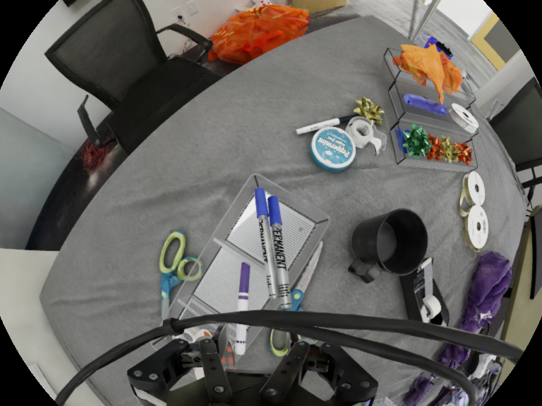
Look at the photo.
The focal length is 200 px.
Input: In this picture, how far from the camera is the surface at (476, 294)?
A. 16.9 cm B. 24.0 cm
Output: B
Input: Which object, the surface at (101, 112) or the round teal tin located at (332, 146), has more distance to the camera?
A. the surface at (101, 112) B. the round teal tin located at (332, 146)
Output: A
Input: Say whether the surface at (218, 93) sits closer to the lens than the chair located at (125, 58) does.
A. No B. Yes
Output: B
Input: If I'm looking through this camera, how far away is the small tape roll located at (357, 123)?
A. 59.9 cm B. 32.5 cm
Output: B
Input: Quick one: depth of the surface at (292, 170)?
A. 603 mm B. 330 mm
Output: B
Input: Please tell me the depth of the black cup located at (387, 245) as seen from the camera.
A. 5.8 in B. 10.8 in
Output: B
